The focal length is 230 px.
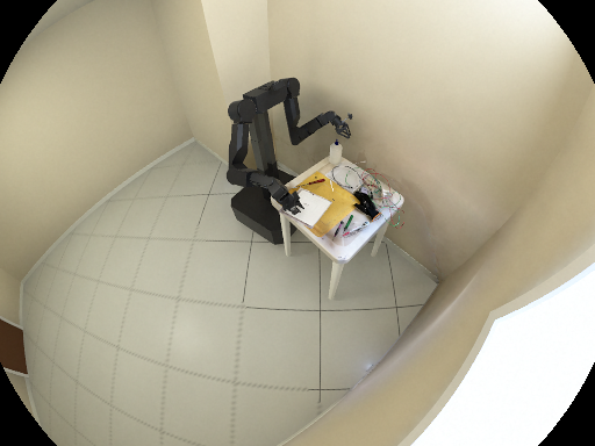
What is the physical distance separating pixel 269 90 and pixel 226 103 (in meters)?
0.774

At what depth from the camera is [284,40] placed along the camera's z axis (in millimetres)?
1278

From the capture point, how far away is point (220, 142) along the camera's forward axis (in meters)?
2.364

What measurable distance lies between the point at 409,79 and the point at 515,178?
0.732 m

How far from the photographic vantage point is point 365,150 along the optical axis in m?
1.465

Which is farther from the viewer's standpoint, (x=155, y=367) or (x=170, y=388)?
(x=155, y=367)

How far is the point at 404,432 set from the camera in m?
0.366

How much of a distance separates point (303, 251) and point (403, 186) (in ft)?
3.183

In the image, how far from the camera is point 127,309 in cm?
161.1

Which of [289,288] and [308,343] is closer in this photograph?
[308,343]

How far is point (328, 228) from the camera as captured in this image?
3.827ft

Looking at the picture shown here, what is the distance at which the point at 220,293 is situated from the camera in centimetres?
171.8

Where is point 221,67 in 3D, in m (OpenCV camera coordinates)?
(-0.599, -1.221, 1.420)

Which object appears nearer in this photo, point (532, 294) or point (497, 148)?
point (532, 294)

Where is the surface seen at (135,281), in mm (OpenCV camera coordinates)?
(-1601, 580, 1784)

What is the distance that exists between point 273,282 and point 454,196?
1.440m

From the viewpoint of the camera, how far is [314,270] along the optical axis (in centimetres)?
180.3
